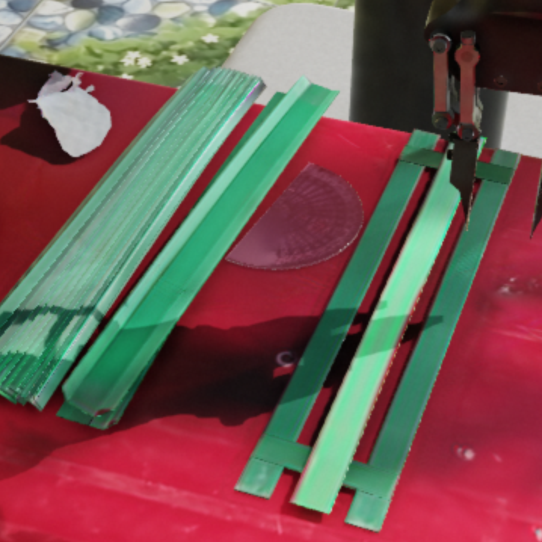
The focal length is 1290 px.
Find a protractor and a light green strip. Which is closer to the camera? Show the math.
Protractor: pixel (325, 198), depth ≈ 74.1 cm
Light green strip: pixel (355, 397), depth ≈ 62.1 cm
Comparison: 62.1 < 74.1
Closer: light green strip
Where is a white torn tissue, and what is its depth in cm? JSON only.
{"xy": [77, 106], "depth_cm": 78.5}
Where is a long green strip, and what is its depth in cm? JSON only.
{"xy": [112, 379], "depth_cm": 62.5}
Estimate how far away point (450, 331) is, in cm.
66.2
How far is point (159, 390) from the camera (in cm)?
62.6
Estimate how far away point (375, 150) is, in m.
0.782
